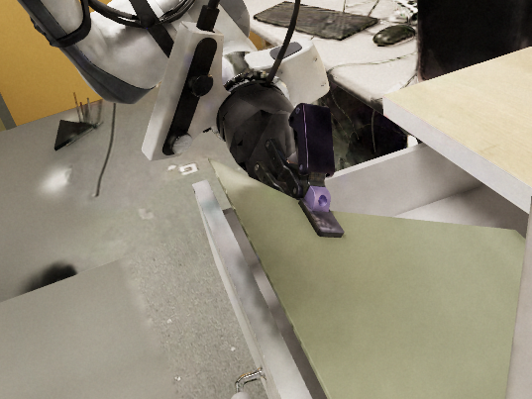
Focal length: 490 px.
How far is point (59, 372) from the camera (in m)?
1.484
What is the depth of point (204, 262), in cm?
175.6
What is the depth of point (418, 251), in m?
0.384
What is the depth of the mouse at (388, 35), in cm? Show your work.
Actual size ≈ 9.8 cm
Edge pixels: (372, 39), (414, 30)
Apparent size = √((414 − 372)² + (39 − 30)²) = 43 px
Distance from the camera = focal length × actual size ÷ apparent size = 490 × 9.8 ÷ 43 = 111.7 cm
